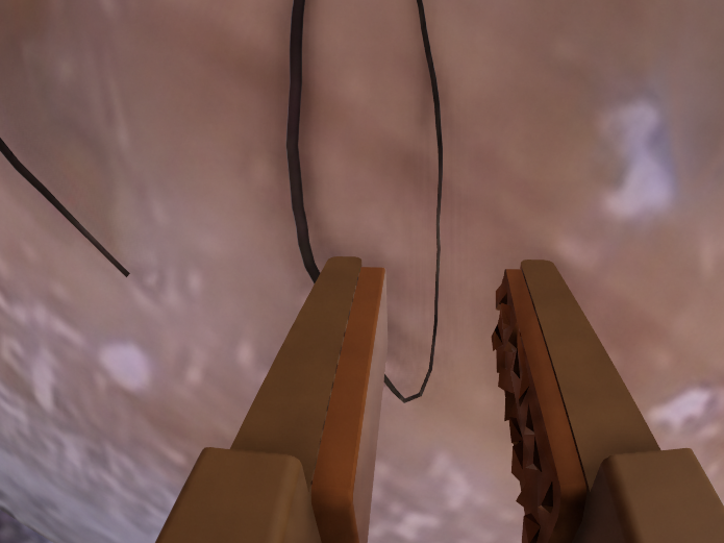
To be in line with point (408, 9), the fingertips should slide 0.4 centimeters to the left.
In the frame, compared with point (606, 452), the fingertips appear higher.
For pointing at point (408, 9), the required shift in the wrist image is up.
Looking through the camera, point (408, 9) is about 7.0 centimeters away.
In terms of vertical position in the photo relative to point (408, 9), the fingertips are further down.
